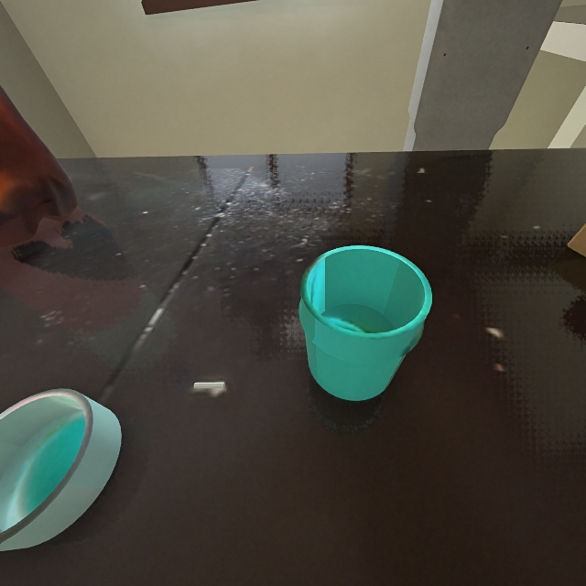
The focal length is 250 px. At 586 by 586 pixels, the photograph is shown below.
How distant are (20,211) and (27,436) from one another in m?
0.146

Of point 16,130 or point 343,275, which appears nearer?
point 343,275

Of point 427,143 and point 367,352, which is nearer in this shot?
point 367,352

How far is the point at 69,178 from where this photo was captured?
188 millimetres

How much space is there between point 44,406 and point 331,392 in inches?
3.77

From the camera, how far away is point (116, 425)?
8.6 cm

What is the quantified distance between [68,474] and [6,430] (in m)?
0.034

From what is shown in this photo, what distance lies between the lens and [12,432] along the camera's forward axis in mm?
81

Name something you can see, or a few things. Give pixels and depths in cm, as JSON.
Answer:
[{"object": "turquoise jar", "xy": [363, 315], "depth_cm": 9.1}]

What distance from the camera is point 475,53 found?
473mm

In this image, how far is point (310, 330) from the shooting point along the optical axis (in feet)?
0.223

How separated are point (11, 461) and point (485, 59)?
77.7 cm

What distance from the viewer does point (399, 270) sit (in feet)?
0.243

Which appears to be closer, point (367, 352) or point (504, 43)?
point (367, 352)

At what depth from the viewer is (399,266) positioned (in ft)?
0.241

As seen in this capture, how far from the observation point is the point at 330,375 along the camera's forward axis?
77 mm

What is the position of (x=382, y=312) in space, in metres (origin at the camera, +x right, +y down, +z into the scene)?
(0.032, 0.007, 0.090)

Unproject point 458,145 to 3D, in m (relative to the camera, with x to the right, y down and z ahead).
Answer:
(0.381, -0.341, 0.583)
